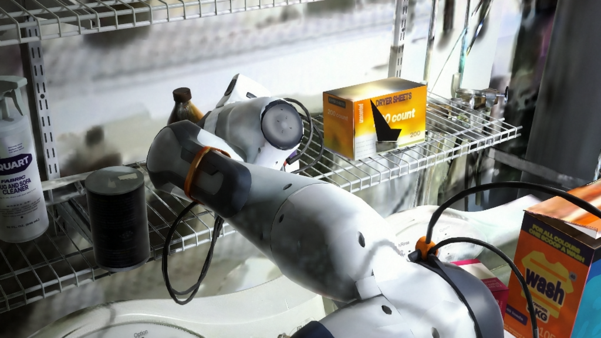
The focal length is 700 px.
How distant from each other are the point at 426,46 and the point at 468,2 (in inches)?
6.53

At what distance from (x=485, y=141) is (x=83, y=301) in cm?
93.0

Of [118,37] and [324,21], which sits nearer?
[118,37]

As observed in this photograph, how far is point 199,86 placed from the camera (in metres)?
1.43

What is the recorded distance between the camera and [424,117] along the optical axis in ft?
4.69

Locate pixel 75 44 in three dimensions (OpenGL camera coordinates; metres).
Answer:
(-0.403, 0.222, -1.245)

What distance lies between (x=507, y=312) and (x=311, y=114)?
2.040 ft

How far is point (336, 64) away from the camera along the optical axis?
64.17 inches

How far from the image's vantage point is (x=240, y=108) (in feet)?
3.15

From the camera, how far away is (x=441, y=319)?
0.62 m

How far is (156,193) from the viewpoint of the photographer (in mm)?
1473

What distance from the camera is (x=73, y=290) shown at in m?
1.45

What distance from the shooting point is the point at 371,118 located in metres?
1.36

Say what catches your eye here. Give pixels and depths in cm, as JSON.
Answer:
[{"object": "orange cardboard box", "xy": [389, 122], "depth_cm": 138.5}, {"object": "dark container", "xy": [122, 206], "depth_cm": 100.1}]

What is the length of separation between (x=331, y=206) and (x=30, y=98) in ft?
2.55

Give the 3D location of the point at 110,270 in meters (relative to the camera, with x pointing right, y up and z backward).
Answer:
(-0.287, -0.154, -1.050)

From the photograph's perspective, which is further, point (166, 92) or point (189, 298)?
point (166, 92)

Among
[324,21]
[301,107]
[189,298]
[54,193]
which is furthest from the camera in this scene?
[324,21]
